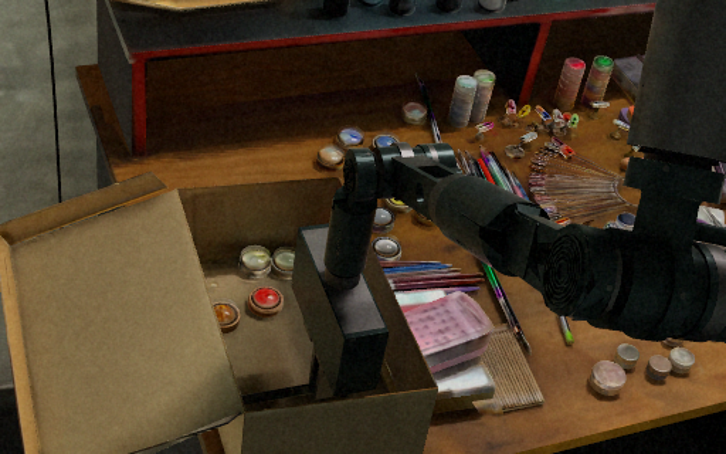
Operator: how far is the spot at <350, 430> from the grey tube at <461, 119> in real life
Robot: 0.6 metres
Operator: Estimate the camera's range to the lilac blue pot at <353, 134>.
Robot: 1.5 metres
Operator: Determine whether the spot at <285, 141> is located at a distance greater than 0.9 metres from the camera. Reply YES or NO.
Robot: YES
Operator: What's the camera depth reading for the grey tube at <461, 119>?
Robot: 1.6 metres
Operator: What's the distance to the spot at <40, 118> from the camera position?
Robot: 1.7 metres
Operator: please estimate depth for the spot at <350, 430>
Robot: 1.1 metres
